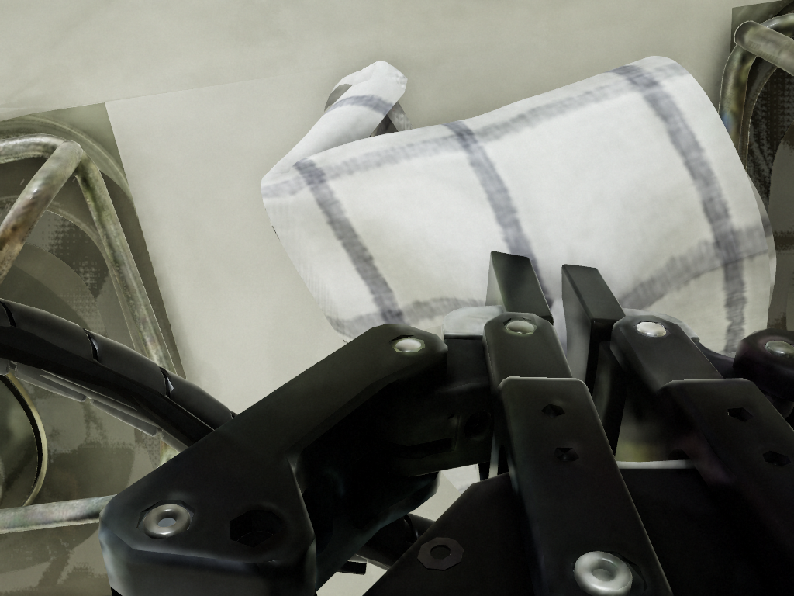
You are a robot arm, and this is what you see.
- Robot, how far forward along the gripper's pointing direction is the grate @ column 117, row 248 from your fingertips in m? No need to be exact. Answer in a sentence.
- I'd say 0.07 meters.
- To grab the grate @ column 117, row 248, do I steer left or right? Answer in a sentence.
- For the grate @ column 117, row 248, it's left.
